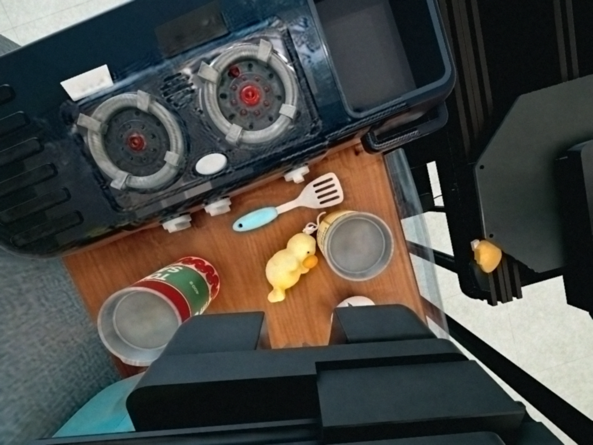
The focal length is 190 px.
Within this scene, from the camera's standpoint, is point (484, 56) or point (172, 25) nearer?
point (172, 25)

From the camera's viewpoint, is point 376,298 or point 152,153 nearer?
point 152,153

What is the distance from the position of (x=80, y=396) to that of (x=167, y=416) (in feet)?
1.041

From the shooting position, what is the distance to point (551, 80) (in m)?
0.221

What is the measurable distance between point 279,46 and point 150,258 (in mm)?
263

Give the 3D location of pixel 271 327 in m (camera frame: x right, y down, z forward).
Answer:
(-0.032, 0.134, 0.240)

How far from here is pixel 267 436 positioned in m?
0.030

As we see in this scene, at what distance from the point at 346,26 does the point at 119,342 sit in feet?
1.195

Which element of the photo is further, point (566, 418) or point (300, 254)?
point (566, 418)

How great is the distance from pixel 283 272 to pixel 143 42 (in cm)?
23.8

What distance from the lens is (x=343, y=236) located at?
17.9 centimetres

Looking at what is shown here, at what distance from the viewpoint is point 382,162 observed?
0.220m

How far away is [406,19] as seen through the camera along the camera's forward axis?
184 mm

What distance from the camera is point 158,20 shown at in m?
0.159

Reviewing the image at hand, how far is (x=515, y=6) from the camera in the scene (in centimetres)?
23.6

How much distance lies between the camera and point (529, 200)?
0.208 metres

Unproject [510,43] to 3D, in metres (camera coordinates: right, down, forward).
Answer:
(0.275, -0.230, 0.241)
